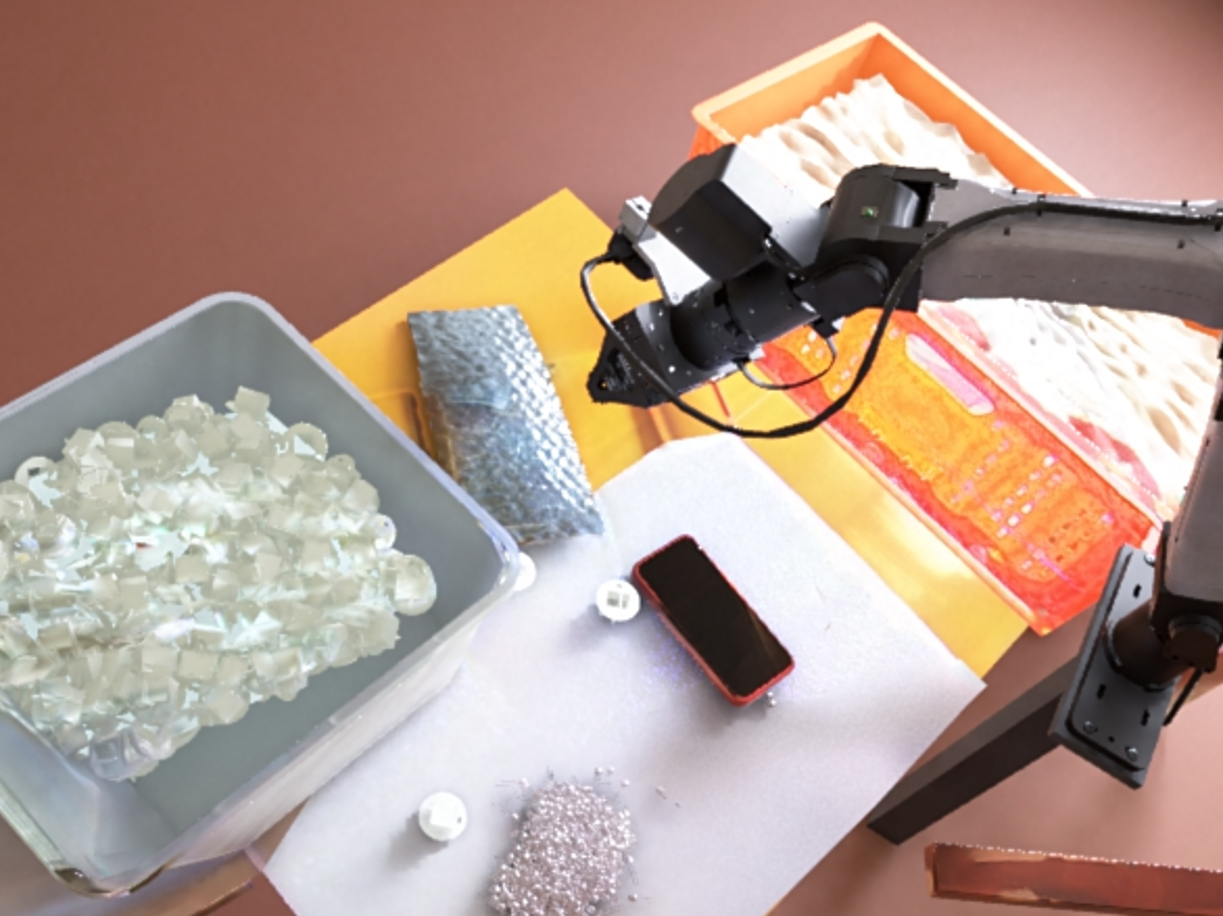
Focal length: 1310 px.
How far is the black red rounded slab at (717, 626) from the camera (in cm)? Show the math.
True span ~ 13.9 cm
Edge pixels: (655, 549), (769, 689)
Span in the image = sqrt((769 - 655)**2 + (689 - 549)**2) = 181 px
Distance = focal length * true span / span in the image = 1310 * 13.9 / 181 = 100.6 cm
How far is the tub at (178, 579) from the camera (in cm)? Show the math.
True span ~ 31.4 cm
Edge pixels: (18, 398), (338, 771)
Span in the image = sqrt((338 - 18)**2 + (771 - 398)**2) = 491 px
Distance = focal length * true span / span in the image = 1310 * 31.4 / 491 = 83.8 cm
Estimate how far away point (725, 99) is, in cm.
156.3
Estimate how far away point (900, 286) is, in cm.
74.8
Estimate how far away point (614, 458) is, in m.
1.07
